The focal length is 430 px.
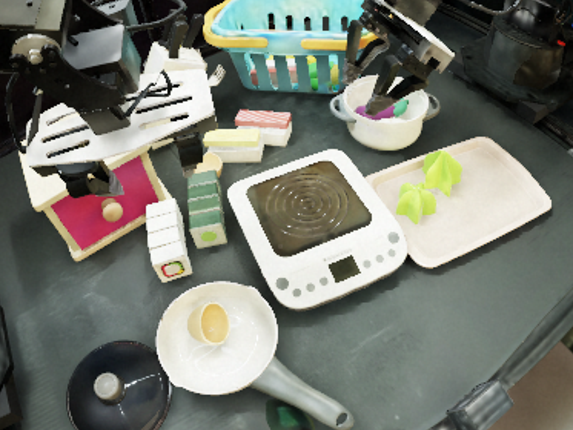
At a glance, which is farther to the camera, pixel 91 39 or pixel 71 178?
pixel 71 178

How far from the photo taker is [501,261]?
44.9cm

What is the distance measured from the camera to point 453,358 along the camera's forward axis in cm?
38.4

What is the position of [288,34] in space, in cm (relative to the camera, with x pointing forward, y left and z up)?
(56.0, -0.4, 24.8)

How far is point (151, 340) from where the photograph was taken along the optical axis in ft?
1.388

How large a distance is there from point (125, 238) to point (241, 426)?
278mm

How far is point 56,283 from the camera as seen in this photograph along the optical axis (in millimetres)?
479

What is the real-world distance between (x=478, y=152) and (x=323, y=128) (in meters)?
0.225

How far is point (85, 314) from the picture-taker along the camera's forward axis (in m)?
0.448

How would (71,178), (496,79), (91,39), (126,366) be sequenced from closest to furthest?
(91,39) → (71,178) → (126,366) → (496,79)

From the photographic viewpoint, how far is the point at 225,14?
63.2 centimetres

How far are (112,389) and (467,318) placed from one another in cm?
35.7

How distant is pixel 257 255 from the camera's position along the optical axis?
442 mm

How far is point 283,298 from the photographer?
414mm

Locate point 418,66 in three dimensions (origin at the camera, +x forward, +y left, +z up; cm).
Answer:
(41.4, -13.6, 15.3)

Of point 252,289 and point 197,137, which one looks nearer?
point 197,137

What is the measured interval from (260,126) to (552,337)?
1.485ft
